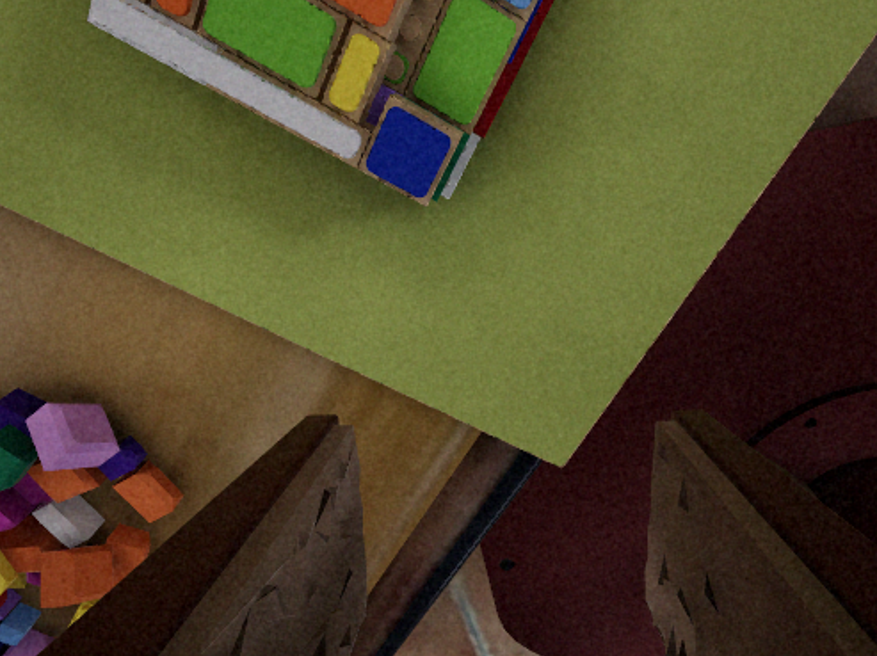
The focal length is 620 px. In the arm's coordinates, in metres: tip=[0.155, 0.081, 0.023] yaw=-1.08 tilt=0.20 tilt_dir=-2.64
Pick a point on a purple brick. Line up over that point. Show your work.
Purple brick: at (127, 461)
Going straight down, the gripper lands at: (496, 262)
Offset right in the image ≈ -0.111 m
Offset up in the image ≈ -0.057 m
Image right, in the arm's axes = (cos(yaw), sin(yaw)) = (cos(-1.08), sin(-1.08)) = (0.471, -0.882)
Image up, in the arm's axes = (-sin(yaw), cos(yaw)) = (0.882, 0.471)
Move = offset right · image right + offset up · image up = -0.111 · (0.471, -0.882) + (-0.057) · (0.882, 0.471) = (-0.103, 0.071) m
Target = tip + move = (0.155, 0.081) + (-0.103, 0.071) = (0.052, 0.152) m
Distance to move = √((-0.103)² + 0.071²) = 0.125 m
Already lined up (within 0.02 m)? 0.125 ≥ 0.02, so no
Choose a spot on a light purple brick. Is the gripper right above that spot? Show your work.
Light purple brick: at (54, 431)
Going straight down, the gripper lands at: (496, 262)
Offset right in the image ≈ -0.121 m
Offset up in the image ≈ -0.041 m
Image right, in the arm's axes = (cos(yaw), sin(yaw)) = (cos(-1.08), sin(-1.08)) = (0.471, -0.882)
Image up, in the arm's axes = (-sin(yaw), cos(yaw)) = (0.882, 0.471)
Move = offset right · image right + offset up · image up = -0.121 · (0.471, -0.882) + (-0.041) · (0.882, 0.471) = (-0.093, 0.087) m
Target = tip + move = (0.155, 0.081) + (-0.093, 0.087) = (0.062, 0.168) m
Distance to move = √((-0.093)² + 0.087²) = 0.127 m
Lined up (within 0.02 m)? 0.127 ≥ 0.02, so no
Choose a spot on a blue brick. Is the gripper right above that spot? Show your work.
Blue brick: at (13, 628)
Going straight down, the gripper lands at: (496, 262)
Offset right in the image ≈ -0.168 m
Offset up in the image ≈ -0.124 m
Image right, in the arm's axes = (cos(yaw), sin(yaw)) = (cos(-1.08), sin(-1.08)) = (0.471, -0.882)
Image up, in the arm's axes = (-sin(yaw), cos(yaw)) = (0.882, 0.471)
Move = offset right · image right + offset up · image up = -0.168 · (0.471, -0.882) + (-0.124) · (0.882, 0.471) = (-0.188, 0.090) m
Target = tip + move = (0.155, 0.081) + (-0.188, 0.090) = (-0.033, 0.171) m
Distance to move = √((-0.188)² + 0.090²) = 0.208 m
Lined up (within 0.02 m)? 0.208 ≥ 0.02, so no
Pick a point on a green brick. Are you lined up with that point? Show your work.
Green brick: at (16, 456)
Going straight down, the gripper lands at: (496, 262)
Offset right in the image ≈ -0.133 m
Offset up in the image ≈ -0.047 m
Image right, in the arm's axes = (cos(yaw), sin(yaw)) = (cos(-1.08), sin(-1.08)) = (0.471, -0.882)
Image up, in the arm's axes = (-sin(yaw), cos(yaw)) = (0.882, 0.471)
Move = offset right · image right + offset up · image up = -0.133 · (0.471, -0.882) + (-0.047) · (0.882, 0.471) = (-0.104, 0.095) m
Target = tip + move = (0.155, 0.081) + (-0.104, 0.095) = (0.051, 0.176) m
Distance to move = √((-0.104)² + 0.095²) = 0.141 m
Lined up (within 0.02 m)? 0.141 ≥ 0.02, so no
